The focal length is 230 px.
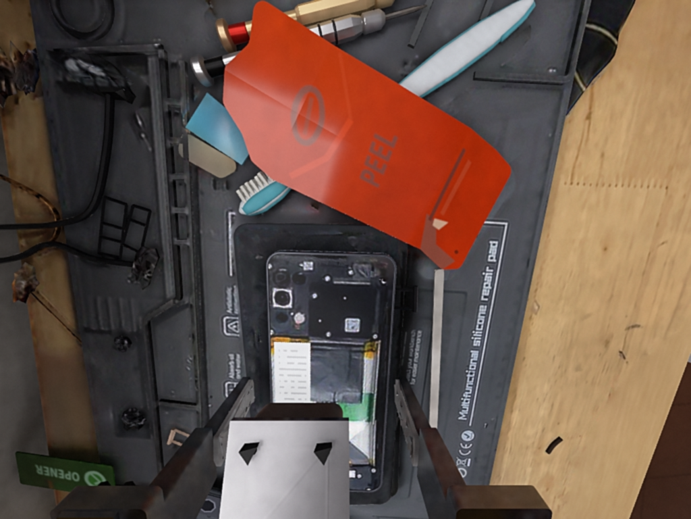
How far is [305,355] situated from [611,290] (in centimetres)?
21.2

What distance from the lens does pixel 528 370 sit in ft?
0.56

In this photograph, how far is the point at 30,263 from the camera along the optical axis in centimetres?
15.9

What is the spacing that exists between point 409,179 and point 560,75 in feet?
0.34

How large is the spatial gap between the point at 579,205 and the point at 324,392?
0.668 feet

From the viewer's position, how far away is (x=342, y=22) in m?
0.12

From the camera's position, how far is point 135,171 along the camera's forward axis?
0.14 metres

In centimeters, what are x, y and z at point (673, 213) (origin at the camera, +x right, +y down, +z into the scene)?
(21.3, -3.0, 15.1)

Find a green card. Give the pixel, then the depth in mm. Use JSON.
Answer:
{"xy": [41, 472], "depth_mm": 181}

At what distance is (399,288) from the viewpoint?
0.14m

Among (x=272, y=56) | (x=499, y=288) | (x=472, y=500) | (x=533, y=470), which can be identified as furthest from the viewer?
(x=533, y=470)

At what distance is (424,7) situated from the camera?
0.412ft

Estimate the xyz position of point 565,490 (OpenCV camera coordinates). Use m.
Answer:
(0.178, 0.187, 0.189)

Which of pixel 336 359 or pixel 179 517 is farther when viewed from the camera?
pixel 336 359

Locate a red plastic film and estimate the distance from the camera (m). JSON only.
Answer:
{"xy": [328, 94], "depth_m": 0.126}

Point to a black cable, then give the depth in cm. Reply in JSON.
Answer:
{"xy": [112, 262], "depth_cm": 15.0}

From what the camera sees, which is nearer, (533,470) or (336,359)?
(336,359)

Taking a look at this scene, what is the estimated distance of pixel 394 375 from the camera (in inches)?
6.02

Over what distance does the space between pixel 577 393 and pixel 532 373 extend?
40 mm

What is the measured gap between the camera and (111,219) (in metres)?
0.15
